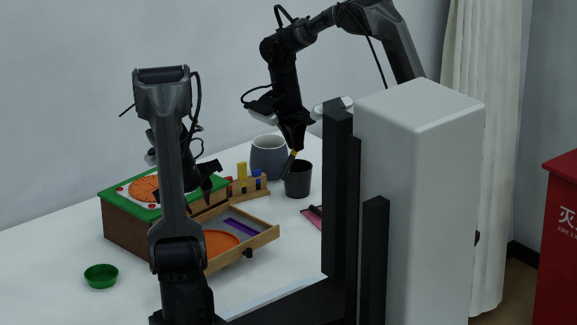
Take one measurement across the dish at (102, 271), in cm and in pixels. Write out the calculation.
Physical span ~ 6.9 cm
Edges: (84, 276), (117, 276)
Span in pixels = 117 - 84 = 33 px
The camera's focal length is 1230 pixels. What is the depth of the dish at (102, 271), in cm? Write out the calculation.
Depth = focal length * physical span / span in pixels = 1230 * 6.9 / 33 = 257.2 cm
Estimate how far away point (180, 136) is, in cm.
228.0
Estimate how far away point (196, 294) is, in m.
2.05
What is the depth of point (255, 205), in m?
2.78
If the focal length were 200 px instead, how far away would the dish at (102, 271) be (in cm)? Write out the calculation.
Depth = focal length * physical span / span in pixels = 200 * 6.9 / 33 = 41.8 cm
